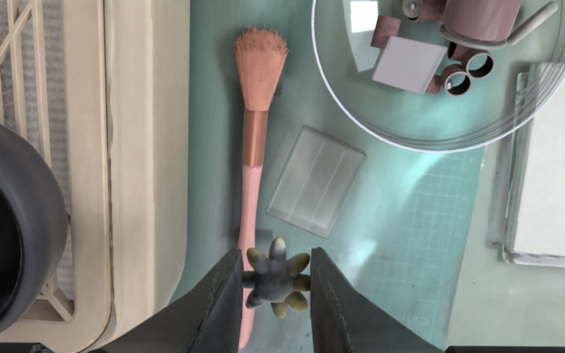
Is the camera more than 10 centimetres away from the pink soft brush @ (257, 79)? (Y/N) Y
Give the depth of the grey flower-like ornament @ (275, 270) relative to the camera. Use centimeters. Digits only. 14.5
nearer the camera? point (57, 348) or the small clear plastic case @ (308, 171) point (57, 348)
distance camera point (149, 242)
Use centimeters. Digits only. 23.6
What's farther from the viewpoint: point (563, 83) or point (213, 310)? point (563, 83)
